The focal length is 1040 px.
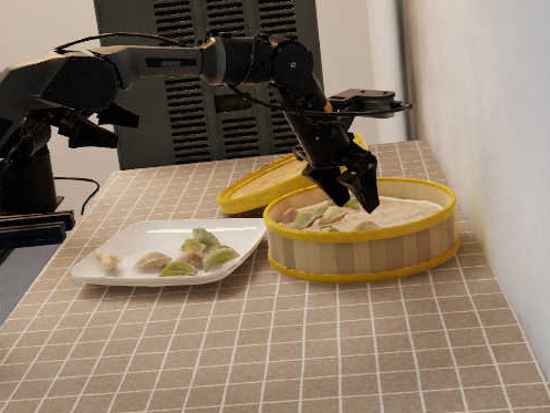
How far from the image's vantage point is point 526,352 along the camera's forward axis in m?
1.088

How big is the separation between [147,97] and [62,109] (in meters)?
0.461

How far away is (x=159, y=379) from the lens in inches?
44.20

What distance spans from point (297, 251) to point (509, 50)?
424 millimetres

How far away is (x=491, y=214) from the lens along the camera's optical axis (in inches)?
51.28

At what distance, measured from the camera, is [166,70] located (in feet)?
3.947

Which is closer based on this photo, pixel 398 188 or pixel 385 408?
pixel 385 408

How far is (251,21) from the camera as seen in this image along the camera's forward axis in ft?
6.736

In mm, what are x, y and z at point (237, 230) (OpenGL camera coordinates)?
(-57, -37, -1570)

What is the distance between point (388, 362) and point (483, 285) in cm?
23.9

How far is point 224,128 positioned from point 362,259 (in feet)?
2.846

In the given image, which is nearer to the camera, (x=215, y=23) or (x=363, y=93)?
(x=363, y=93)

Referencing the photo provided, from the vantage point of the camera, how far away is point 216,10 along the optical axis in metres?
2.052

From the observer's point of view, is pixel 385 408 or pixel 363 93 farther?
pixel 363 93

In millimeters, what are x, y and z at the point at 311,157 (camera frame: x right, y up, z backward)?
(47, 62, -1328)

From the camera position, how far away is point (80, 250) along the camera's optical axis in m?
1.610

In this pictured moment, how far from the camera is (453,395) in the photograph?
1013mm
